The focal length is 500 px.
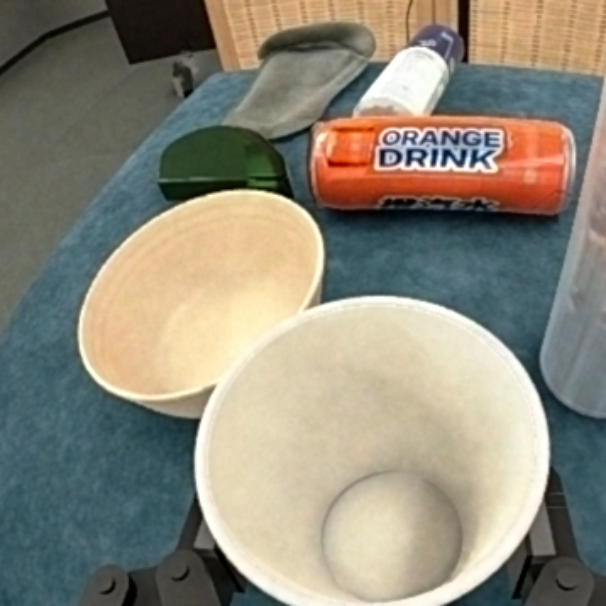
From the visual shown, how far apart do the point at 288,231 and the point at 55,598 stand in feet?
0.71

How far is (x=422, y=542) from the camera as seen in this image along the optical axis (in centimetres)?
15.6

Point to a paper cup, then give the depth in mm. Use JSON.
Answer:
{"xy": [352, 478], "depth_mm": 176}

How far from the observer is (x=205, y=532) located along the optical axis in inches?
4.25

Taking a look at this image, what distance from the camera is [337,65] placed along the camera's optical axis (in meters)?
0.43

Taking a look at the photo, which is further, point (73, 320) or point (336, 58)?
point (336, 58)

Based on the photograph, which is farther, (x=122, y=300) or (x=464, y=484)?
(x=122, y=300)

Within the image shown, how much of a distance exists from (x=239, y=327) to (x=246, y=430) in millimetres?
141

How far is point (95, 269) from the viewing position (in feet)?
1.12

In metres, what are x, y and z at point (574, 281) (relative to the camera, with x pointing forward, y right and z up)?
(0.153, 0.092, 0.010)

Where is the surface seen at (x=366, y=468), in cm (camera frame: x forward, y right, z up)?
(17.5, 2.2, -6.0)

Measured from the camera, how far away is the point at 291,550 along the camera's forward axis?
0.13 meters

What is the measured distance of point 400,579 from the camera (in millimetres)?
149

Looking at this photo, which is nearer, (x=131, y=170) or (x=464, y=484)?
(x=464, y=484)

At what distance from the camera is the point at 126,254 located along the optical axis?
9.85 inches

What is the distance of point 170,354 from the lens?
0.847 feet

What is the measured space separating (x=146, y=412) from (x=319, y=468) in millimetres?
127

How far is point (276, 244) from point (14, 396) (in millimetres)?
198
